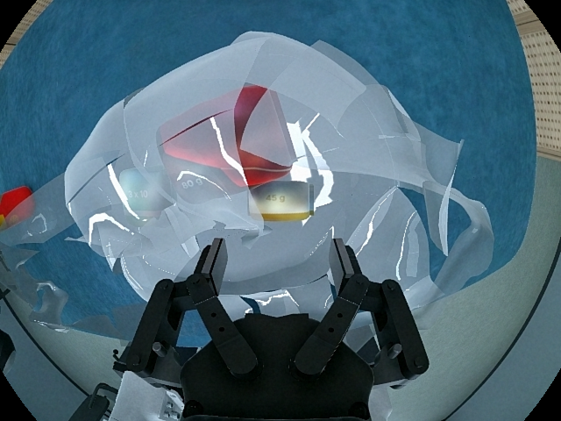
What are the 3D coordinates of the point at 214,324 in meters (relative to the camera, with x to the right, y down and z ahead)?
(-0.029, 0.051, 0.086)

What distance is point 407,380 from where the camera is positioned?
6.8 centimetres

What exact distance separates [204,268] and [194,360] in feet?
0.191

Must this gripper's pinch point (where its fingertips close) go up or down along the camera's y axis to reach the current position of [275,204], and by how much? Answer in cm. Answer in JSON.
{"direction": "up", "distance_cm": 3.0}

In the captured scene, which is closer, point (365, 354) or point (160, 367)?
point (160, 367)

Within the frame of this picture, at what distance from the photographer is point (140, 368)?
0.065 metres

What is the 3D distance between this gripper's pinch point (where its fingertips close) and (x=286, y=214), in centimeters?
3.0

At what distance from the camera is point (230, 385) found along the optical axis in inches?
2.63

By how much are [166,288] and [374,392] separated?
1.414 feet

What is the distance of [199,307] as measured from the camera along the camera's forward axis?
0.307ft

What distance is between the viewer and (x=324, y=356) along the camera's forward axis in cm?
7.1

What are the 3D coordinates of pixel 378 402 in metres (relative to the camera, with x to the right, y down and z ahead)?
(0.183, 0.358, 0.276)

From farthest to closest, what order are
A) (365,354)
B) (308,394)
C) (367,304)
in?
(365,354) > (367,304) > (308,394)

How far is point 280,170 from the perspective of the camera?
6.48 inches

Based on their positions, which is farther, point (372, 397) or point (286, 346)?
point (372, 397)

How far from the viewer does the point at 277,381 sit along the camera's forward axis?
69 millimetres

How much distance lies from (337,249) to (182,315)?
0.107 metres

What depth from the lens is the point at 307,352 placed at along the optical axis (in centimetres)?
7.4

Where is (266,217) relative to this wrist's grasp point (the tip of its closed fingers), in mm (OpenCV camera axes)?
(-10, -21, 22)

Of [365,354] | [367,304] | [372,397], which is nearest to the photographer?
[367,304]

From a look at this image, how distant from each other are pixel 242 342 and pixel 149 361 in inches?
1.80

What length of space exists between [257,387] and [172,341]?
5.8 centimetres

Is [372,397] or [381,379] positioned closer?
[381,379]

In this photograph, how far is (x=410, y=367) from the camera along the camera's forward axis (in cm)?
6.7

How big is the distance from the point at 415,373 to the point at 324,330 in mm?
47

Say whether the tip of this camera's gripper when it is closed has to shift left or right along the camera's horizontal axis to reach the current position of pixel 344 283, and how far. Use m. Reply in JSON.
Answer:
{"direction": "right", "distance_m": 0.040}

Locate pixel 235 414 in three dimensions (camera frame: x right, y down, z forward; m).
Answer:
(-0.016, 0.074, 0.055)
